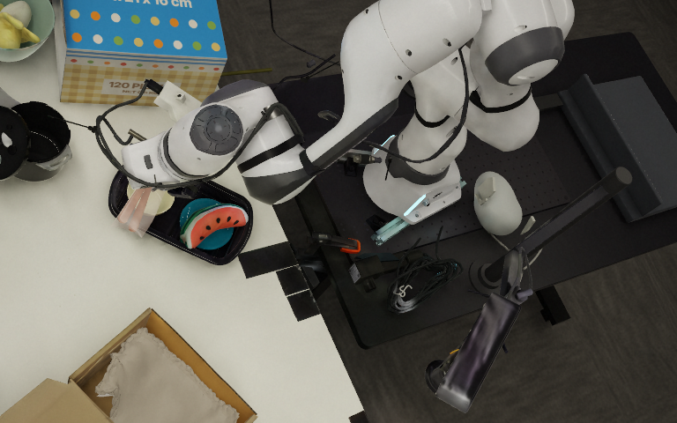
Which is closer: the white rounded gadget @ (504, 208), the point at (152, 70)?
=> The point at (152, 70).
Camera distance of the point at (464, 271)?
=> Roughly 1.69 m.
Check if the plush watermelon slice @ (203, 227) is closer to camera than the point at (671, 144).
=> Yep.
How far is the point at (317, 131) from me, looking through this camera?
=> Roughly 1.71 m.
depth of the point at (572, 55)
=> Roughly 2.15 m.
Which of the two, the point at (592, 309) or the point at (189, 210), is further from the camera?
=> The point at (592, 309).
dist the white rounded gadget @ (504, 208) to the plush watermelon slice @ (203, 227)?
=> Roughly 0.64 m.
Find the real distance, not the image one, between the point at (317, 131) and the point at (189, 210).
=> Roughly 0.38 m.
